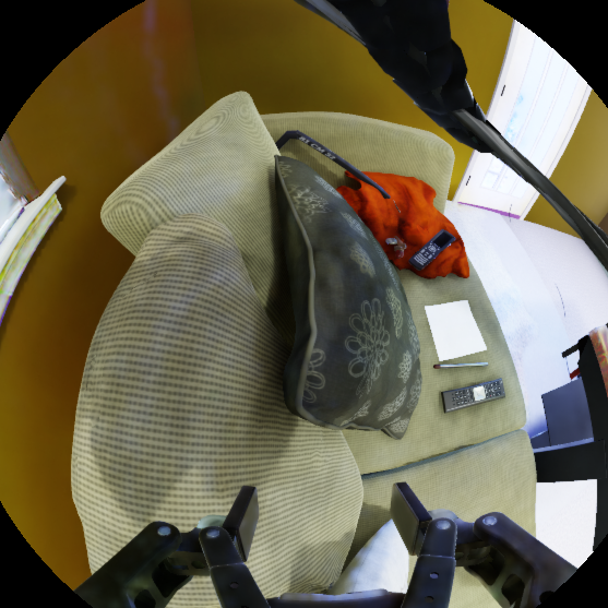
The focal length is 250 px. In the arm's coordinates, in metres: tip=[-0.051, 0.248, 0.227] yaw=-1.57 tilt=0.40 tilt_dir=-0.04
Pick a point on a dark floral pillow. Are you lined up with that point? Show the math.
Dark floral pillow: pixel (343, 361)
Spot straight below the gripper: (316, 467)
Gap right in the image ≈ 0.021 m
Gap up in the image ≈ 0.103 m
Image right, in the arm's axes = (cos(yaw), sin(yaw)) = (cos(-1.57), sin(-1.57)) = (0.001, -1.000)
Image up, in the arm's axes = (-sin(yaw), cos(yaw)) = (1.000, 0.001)
Move = gap right * image right + gap up * image up = 0.021 * (0.001, -1.000) + 0.103 * (1.000, 0.001) = (0.103, -0.021) m
New position = tip + move = (-0.051, 0.248) + (0.103, -0.021) = (0.052, 0.227) m
Length of the move = sqrt(0.103^2 + (-0.021)^2) = 0.105 m
Lined up (within 0.02 m)? 0.105 >= 0.02, so no
